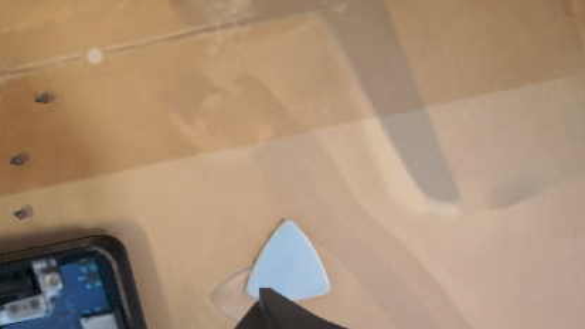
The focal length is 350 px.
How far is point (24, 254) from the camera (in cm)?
14.3
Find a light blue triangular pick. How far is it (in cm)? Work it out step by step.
Location: (308, 277)
Edge pixels: (250, 274), (317, 252)
Apparent size = √((317 - 250)² + (274 - 252)²) = 71 px
True size ≈ 3.0 cm
Distance = focal length · true size / apparent size = 350 · 3.0 / 71 = 14.8 cm
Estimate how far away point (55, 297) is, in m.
0.14
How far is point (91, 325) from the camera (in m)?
0.14
